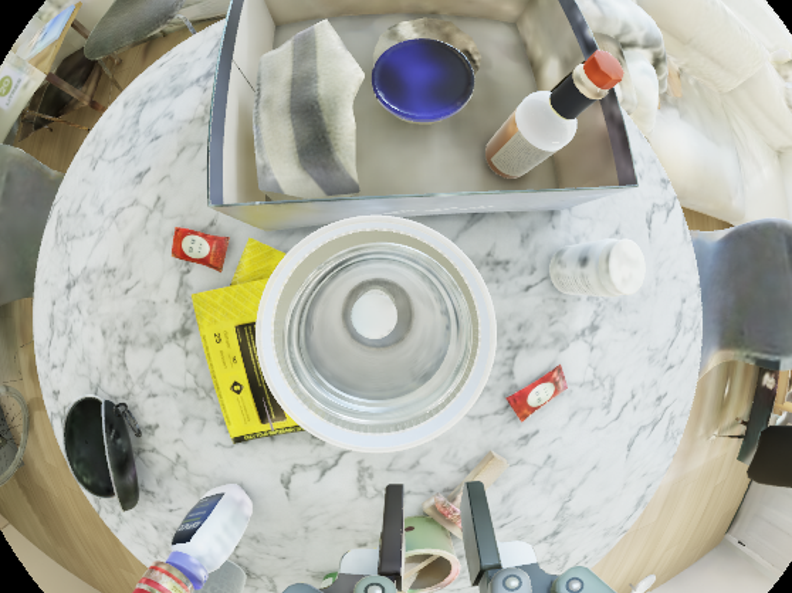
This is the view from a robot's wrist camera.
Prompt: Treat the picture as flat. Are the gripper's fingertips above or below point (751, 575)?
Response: The gripper's fingertips appear above point (751, 575) in the picture.

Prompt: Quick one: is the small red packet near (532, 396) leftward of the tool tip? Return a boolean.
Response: false

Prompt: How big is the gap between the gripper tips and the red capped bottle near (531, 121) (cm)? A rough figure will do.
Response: The fingertips are 24 cm from the red capped bottle near (531, 121).

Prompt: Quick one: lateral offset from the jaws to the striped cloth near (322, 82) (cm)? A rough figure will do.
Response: Best guess: 7 cm to the left.

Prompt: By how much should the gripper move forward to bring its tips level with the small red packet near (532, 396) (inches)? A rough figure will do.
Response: I'd say 7 in.

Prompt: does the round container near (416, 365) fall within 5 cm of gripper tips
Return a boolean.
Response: false

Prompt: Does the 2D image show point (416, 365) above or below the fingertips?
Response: Point (416, 365) appears above the fingertips in the 2D image.

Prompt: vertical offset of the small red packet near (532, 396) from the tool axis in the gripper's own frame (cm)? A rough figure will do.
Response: The up/down offset of the small red packet near (532, 396) from the tool axis, in the gripper's own frame, is 9 cm down.

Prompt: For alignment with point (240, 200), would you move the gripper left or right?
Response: Point (240, 200)? left.

